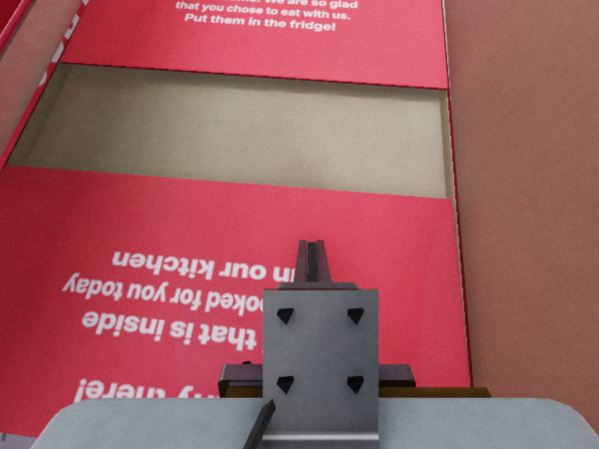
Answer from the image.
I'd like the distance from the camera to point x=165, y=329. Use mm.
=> 197 millimeters
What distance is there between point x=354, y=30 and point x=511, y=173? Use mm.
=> 178 millimeters
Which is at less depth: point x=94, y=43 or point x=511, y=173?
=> point x=511, y=173
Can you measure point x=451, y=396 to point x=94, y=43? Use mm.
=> 340 millimeters
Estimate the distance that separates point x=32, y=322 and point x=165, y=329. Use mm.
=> 75 millimeters
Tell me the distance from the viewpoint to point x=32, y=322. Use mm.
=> 200 millimeters
